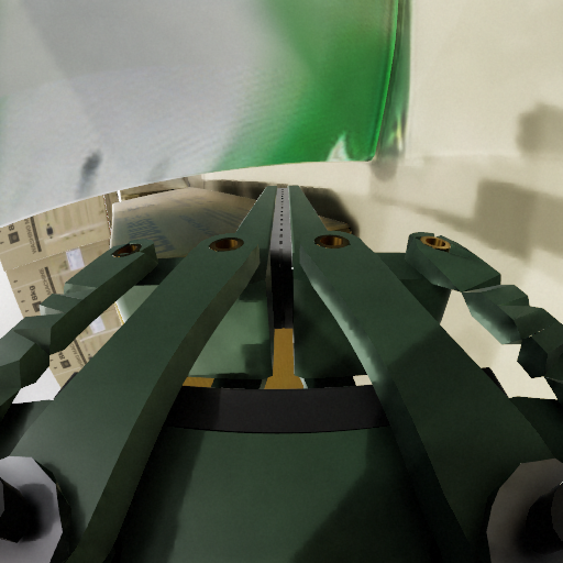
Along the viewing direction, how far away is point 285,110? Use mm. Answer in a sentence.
The z-distance from the camera to point 285,110 is 107 mm.
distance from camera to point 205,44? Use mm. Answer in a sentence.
The range from the camera to point 205,44 is 73 mm.
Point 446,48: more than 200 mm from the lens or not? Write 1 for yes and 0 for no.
0
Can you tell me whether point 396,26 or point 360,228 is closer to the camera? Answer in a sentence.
In the depth comparison of point 396,26 and point 360,228, the closer one is point 396,26.
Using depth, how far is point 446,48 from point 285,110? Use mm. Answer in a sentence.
The Euclidean distance from point 446,48 to point 285,110 measures 96 mm.
